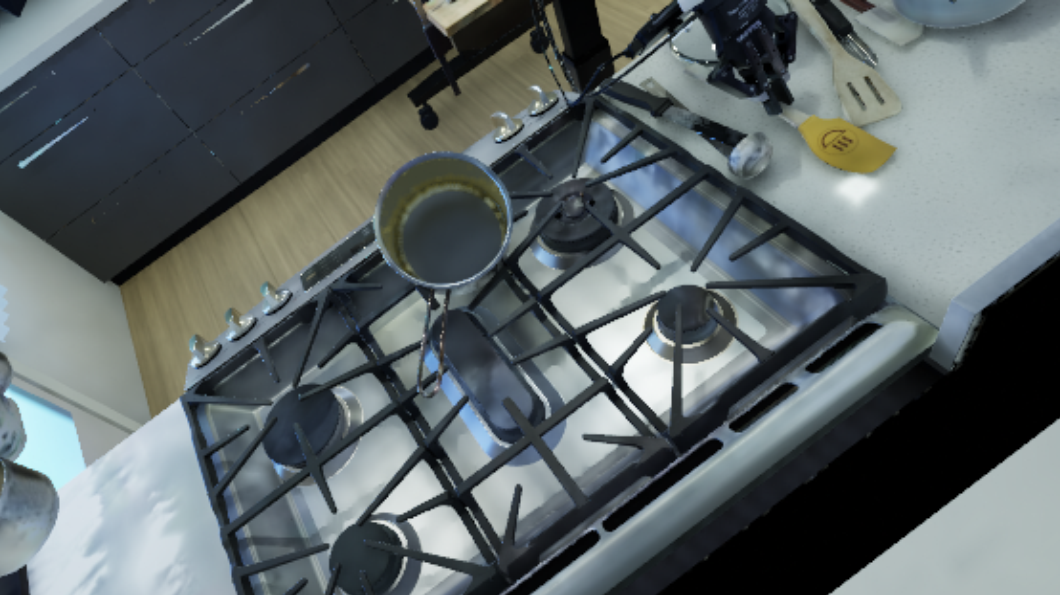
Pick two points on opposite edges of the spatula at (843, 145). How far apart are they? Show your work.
Physical size ≈ 14.0 cm
Endpoints: (782, 112), (881, 166)
Apparent size = √((881 - 782)² + (166 - 112)²) = 113 px
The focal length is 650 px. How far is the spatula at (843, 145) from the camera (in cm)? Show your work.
Depth = focal length × physical size / apparent size = 650 × 14.0 / 113 = 80.5 cm
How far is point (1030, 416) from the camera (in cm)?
112.1
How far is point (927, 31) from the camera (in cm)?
85.9
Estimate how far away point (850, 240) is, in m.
0.747
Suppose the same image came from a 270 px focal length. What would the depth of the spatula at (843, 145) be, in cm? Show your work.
Depth = focal length × physical size / apparent size = 270 × 14.0 / 113 = 33.5 cm
